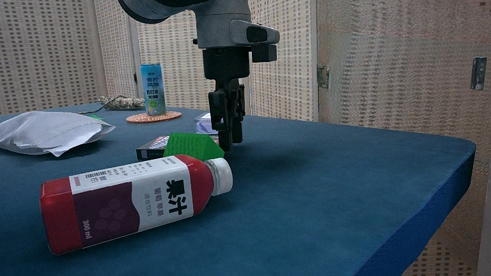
- is the blue drink can at pixel x=158, y=104 over 9.5 cm wide
True or false?
- False.
- Actual length of the blue drink can at pixel x=158, y=104, please. Roughly is fine.
- 15 cm.
- Edge to edge, how wide is the red juice bottle at pixel x=129, y=187? Roughly is fine.
- 7 cm.
